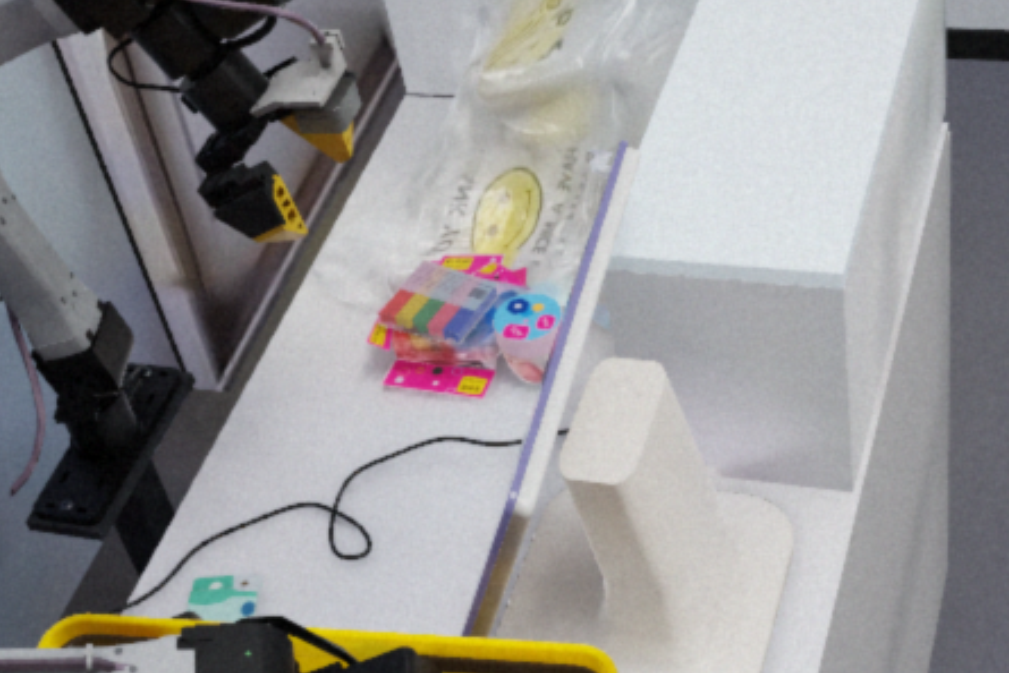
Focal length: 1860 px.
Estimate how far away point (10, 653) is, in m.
1.137
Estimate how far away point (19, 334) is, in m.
1.649
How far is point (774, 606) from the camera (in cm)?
149.9
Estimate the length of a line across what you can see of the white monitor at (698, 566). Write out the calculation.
True size ≈ 22.3 cm
Opposite edges: (544, 511), (782, 596)
Size in pixels = √((782 - 544)² + (596 - 511)²) = 253 px
